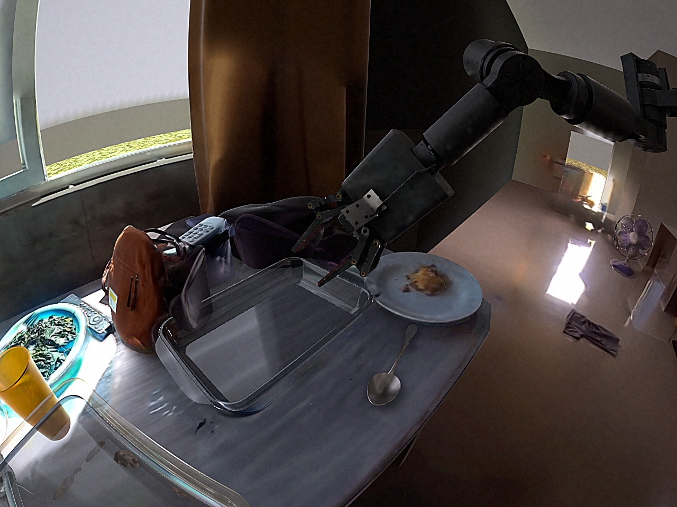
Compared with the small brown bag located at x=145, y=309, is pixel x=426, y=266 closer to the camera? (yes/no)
no
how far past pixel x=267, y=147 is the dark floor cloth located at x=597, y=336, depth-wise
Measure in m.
~0.62 metres
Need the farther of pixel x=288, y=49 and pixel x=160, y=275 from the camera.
pixel x=288, y=49
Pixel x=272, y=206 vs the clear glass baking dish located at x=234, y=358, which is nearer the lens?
the clear glass baking dish located at x=234, y=358
